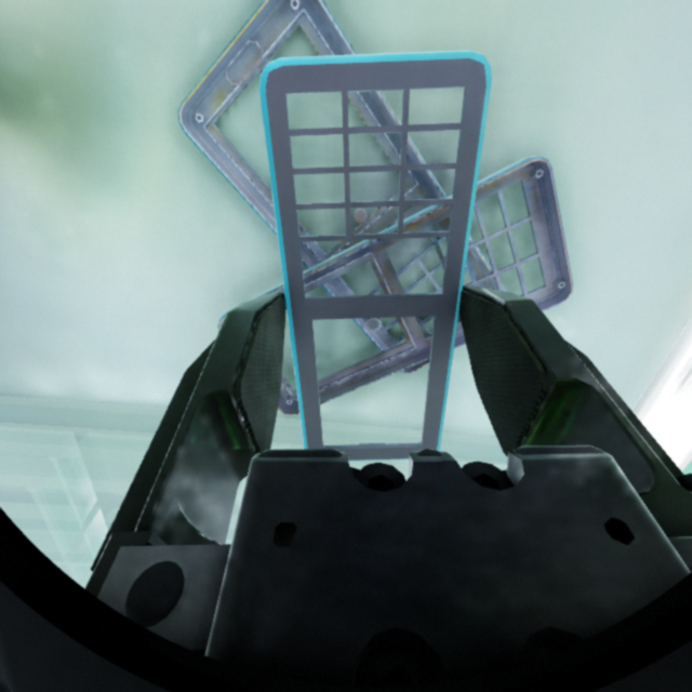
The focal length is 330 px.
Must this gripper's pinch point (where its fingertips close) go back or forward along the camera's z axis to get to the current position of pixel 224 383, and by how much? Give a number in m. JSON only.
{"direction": "back", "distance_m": 0.049}

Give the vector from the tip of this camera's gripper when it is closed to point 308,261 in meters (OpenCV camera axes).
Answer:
(-0.023, -0.018, 0.023)

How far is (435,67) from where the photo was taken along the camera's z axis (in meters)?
0.076

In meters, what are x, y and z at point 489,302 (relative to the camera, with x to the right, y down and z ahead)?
(0.035, -0.011, 0.083)

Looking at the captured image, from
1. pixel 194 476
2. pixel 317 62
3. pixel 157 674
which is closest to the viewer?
pixel 157 674

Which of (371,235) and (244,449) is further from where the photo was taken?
(371,235)

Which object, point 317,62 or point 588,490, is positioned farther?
point 317,62

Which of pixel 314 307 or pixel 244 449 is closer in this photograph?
pixel 244 449

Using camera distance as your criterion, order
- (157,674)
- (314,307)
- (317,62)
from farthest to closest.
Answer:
(314,307), (317,62), (157,674)

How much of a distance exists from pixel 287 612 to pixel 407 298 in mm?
90

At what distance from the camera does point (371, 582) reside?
24 millimetres

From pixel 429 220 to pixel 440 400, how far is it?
0.065 m

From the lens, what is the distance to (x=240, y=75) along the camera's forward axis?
0.347 ft

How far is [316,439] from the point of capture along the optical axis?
0.131 m

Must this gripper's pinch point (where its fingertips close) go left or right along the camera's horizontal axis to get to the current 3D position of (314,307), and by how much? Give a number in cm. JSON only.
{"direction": "left", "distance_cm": 1.9}

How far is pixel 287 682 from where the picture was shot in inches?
0.50

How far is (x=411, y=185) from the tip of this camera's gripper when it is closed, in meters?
0.047

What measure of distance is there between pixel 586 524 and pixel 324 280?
114 mm

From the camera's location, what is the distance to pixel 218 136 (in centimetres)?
11.3

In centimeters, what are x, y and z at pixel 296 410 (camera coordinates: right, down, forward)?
(-2.3, 3.0, 15.4)

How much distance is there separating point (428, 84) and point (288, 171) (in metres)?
0.039

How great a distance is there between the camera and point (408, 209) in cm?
12.5

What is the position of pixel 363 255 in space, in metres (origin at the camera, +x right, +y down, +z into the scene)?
(0.007, -0.033, 0.124)

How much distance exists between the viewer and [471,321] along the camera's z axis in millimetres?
95

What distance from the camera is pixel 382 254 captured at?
125 mm

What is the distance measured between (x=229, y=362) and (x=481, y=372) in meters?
0.064
